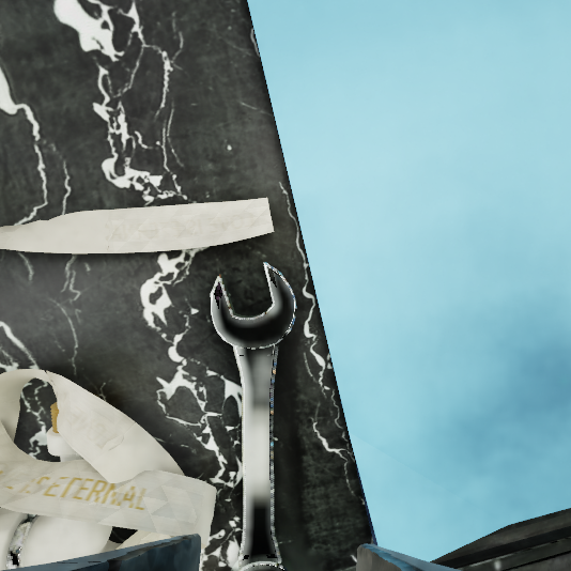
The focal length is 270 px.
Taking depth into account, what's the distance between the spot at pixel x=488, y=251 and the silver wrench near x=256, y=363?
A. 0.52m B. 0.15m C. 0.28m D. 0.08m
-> B. 0.15m
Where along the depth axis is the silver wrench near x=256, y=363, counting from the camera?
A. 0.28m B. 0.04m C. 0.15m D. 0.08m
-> C. 0.15m
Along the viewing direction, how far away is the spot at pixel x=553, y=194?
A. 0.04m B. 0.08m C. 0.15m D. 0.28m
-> C. 0.15m
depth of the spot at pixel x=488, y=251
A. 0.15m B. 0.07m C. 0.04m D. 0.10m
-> A. 0.15m
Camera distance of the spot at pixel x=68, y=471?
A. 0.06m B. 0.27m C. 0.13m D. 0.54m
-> C. 0.13m
